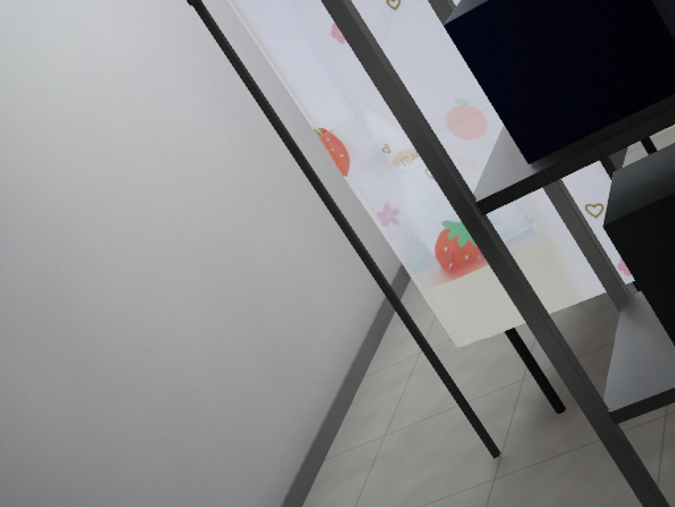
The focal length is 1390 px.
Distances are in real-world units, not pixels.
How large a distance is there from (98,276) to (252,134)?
1.46 m

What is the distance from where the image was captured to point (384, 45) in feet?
13.20

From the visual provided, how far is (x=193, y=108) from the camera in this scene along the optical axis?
560.6cm

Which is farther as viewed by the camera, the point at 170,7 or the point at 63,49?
the point at 170,7

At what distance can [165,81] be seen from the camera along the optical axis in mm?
5516

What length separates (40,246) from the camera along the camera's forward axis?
14.687 feet

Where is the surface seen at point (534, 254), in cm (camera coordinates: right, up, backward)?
(59.0, -0.2, -417.3)

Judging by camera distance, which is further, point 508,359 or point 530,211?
point 508,359

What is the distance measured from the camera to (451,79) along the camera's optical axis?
4.00m

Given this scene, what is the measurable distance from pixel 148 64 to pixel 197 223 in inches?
26.94

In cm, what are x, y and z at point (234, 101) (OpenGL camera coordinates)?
(-43.9, 64.5, -590.9)

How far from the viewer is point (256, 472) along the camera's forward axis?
16.268ft

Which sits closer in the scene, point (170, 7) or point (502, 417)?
point (502, 417)

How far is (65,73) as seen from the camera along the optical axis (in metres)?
4.97

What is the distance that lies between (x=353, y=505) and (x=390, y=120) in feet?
4.78

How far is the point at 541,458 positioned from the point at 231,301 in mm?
1454

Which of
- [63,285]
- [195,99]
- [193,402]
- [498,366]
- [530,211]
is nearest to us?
[530,211]

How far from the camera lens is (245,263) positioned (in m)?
5.46

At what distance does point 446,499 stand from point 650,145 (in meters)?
1.50

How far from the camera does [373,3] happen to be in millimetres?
3978

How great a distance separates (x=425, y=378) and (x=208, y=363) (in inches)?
36.84

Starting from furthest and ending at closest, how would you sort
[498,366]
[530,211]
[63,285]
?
[498,366], [63,285], [530,211]

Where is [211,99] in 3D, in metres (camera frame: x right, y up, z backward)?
(-0.520, 0.634, -5.758)
